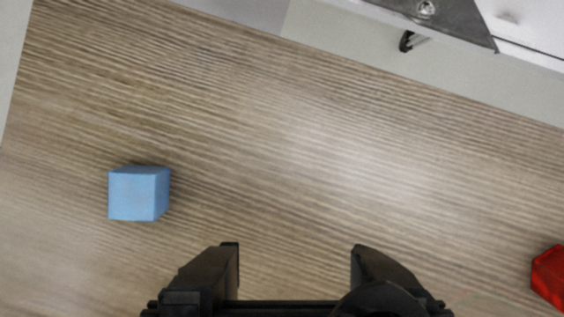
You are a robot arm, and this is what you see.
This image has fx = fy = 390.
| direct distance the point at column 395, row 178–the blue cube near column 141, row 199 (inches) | 6.5 |
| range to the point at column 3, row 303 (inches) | 11.1 |
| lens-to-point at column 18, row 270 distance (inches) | 11.0 |
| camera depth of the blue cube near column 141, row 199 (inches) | 9.5 |
